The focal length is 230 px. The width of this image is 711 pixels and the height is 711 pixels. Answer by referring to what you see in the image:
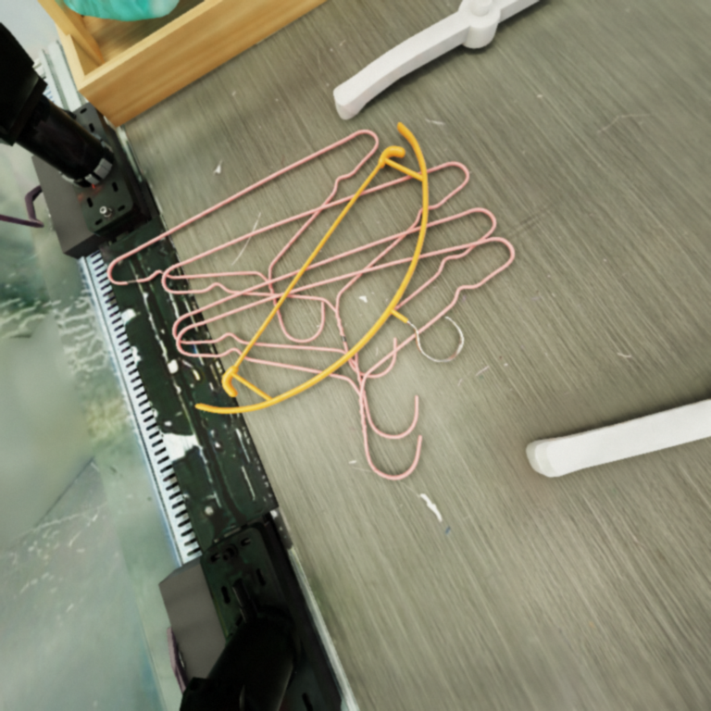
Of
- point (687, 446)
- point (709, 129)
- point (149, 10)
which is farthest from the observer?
point (149, 10)

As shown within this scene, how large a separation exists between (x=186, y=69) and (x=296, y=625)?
2.283 ft

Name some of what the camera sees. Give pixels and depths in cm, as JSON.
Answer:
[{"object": "orange hanger", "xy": [384, 158], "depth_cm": 27.5}, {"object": "pink hanger", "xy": [415, 463], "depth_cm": 23.3}]

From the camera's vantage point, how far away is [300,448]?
263mm

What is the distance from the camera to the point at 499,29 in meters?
0.29

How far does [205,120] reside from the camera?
1.095ft

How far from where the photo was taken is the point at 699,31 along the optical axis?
262 mm

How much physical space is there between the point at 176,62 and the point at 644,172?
603 millimetres

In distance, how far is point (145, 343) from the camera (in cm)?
30.0

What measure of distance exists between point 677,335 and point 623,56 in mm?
330

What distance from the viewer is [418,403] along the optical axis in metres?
0.25

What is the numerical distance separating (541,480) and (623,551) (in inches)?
3.44

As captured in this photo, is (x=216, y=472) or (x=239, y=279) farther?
(x=239, y=279)

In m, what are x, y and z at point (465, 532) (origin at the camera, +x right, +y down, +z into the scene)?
(0.110, 0.177, 0.233)

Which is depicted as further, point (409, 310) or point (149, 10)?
point (149, 10)

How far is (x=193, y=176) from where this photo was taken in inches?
12.79

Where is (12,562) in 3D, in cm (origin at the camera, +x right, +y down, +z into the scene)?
(-42.5, 25.6, 28.8)

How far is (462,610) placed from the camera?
22.5cm
